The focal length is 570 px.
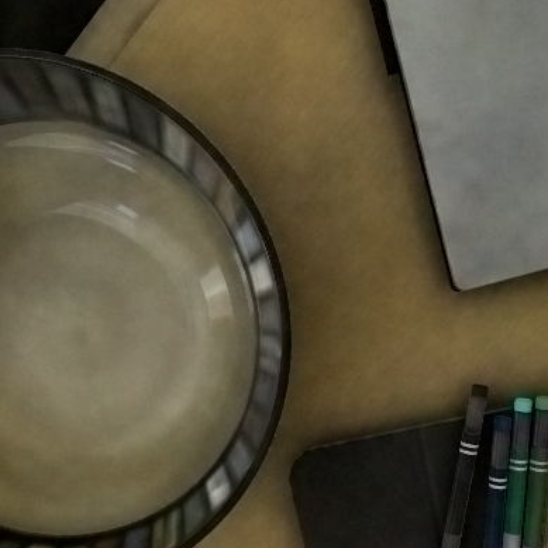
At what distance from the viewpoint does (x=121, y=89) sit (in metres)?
0.216

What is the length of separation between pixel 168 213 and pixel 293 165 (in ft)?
0.197

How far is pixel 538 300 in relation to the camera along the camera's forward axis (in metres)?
0.246

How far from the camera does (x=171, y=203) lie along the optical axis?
24.3cm

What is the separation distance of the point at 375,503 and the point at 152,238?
5.98 inches

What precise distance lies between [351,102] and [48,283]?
15.7cm

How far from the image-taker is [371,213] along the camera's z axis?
0.851 feet

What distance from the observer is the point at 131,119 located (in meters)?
0.227

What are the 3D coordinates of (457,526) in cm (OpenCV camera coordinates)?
(7.9, 10.9, 22.5)

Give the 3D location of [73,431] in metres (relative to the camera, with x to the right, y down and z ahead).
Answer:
(-0.090, 0.073, 0.261)

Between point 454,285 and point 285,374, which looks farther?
point 454,285

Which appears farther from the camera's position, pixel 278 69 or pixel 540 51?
pixel 278 69

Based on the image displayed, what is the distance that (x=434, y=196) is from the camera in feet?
0.780

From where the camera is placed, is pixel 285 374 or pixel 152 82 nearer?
pixel 285 374

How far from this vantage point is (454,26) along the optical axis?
0.791 feet

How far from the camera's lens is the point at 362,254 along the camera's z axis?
0.848ft

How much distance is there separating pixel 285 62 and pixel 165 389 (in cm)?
15.3
